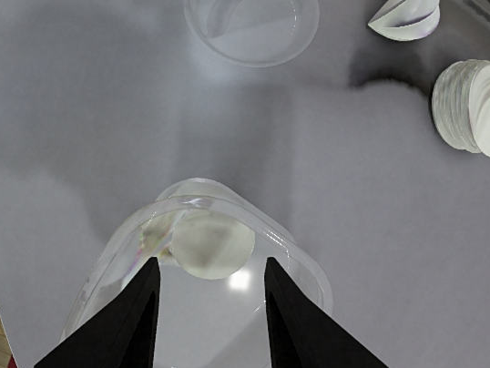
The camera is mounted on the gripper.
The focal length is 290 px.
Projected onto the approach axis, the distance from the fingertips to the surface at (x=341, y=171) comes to 3.7 centimeters.
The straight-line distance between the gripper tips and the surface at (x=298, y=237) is 5.3 centimeters.
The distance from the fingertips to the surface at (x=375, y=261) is 10.4 centimeters.
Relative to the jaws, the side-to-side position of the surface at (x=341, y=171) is 6.7 centimeters to the right.
